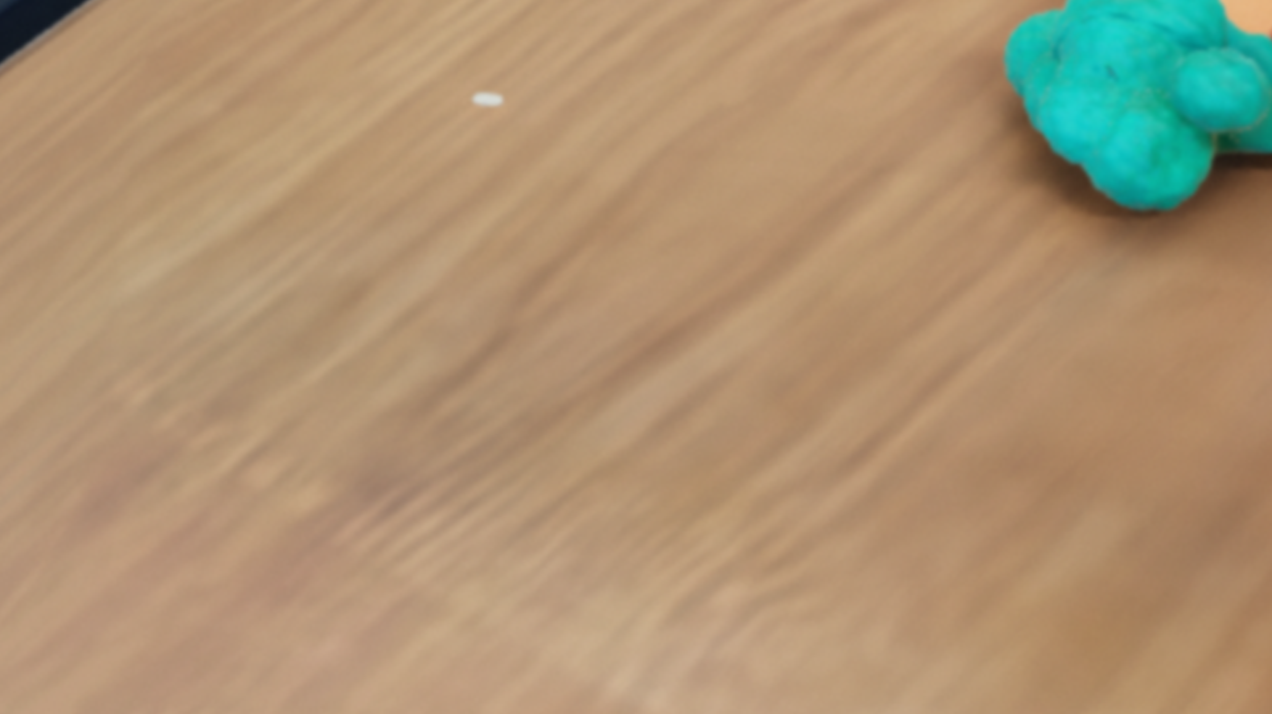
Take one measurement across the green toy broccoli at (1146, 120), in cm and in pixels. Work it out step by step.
True size ≈ 3.9 cm
Endpoints: (1092, 182), (1232, 22)
Apparent size = √((1232 − 1092)² + (182 − 22)²) = 213 px
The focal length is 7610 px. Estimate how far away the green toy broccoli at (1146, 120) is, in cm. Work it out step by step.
Depth = focal length × true size ÷ apparent size = 7610 × 3.9 ÷ 213 = 139.3 cm
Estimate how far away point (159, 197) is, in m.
1.310
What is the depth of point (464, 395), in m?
1.265
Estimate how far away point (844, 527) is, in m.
1.239
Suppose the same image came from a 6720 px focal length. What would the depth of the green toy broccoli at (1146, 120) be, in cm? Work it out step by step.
Depth = focal length × true size ÷ apparent size = 6720 × 3.9 ÷ 213 = 123.0 cm
